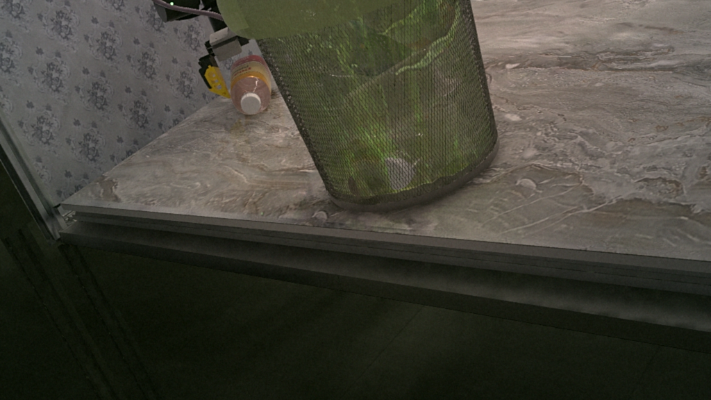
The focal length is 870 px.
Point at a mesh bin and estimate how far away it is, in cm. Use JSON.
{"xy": [435, 192], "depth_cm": 94.3}
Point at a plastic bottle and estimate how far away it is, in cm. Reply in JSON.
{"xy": [248, 67], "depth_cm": 142.9}
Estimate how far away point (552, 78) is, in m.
1.135
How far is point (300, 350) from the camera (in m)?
2.160
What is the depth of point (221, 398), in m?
2.091
